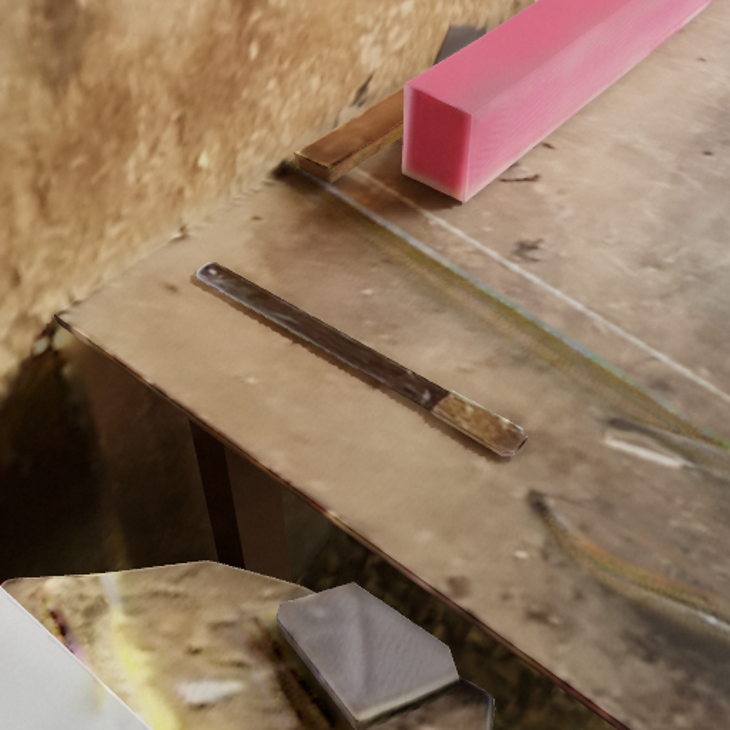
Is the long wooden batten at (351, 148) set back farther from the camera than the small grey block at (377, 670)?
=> yes
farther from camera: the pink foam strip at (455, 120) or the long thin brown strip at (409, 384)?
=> Between the long thin brown strip at (409, 384) and the pink foam strip at (455, 120), the one that lies farther from the camera is the pink foam strip.
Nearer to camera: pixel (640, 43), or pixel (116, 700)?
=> Looking at pixel (640, 43) and pixel (116, 700), what sits nearer the lens is pixel (116, 700).
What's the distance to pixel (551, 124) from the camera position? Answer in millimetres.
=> From the viewpoint of this photo, pixel (551, 124) is 899 millimeters away.
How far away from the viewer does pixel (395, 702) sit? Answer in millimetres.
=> In this image, the depth of pixel (395, 702) is roughly 522 millimeters.
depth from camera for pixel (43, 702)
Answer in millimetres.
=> Pixel (43, 702) appears at a camera distance of 527 millimeters.
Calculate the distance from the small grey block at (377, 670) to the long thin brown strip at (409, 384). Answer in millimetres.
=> The vector from the small grey block at (377, 670) to the long thin brown strip at (409, 384) has a length of 213 millimeters.
